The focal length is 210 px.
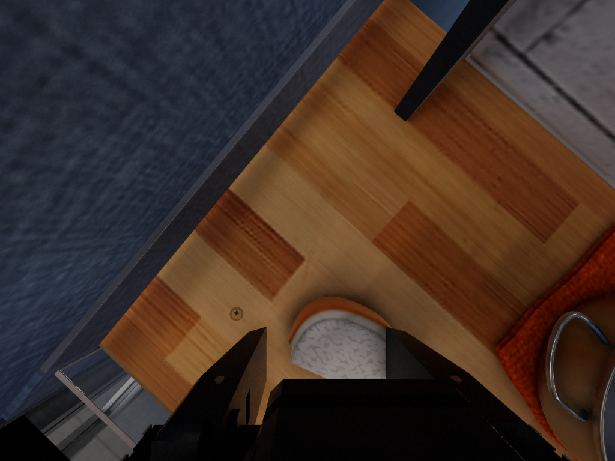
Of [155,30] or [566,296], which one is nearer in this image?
[155,30]

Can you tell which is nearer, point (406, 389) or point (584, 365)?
point (406, 389)

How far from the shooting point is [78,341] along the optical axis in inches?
3.85

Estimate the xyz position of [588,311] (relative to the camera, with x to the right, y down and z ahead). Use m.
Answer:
(0.141, 0.040, 0.103)

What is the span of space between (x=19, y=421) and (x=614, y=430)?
0.355 metres

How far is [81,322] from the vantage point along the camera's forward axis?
0.094m

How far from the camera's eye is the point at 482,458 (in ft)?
0.066

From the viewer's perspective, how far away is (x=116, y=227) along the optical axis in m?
0.077

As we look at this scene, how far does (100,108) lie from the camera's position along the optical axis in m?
0.049

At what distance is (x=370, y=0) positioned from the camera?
0.363 ft

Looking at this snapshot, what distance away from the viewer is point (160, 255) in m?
0.107

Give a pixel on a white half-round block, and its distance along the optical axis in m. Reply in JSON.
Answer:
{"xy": [345, 343], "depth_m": 0.098}

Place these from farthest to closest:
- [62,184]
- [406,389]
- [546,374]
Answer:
[546,374] > [62,184] > [406,389]

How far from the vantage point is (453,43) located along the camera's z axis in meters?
0.076

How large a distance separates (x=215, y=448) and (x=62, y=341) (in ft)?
0.339

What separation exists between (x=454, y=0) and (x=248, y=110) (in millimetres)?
509

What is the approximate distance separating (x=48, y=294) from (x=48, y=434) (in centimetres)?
23.6

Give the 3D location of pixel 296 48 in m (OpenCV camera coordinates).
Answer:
(-0.005, -0.083, 0.094)
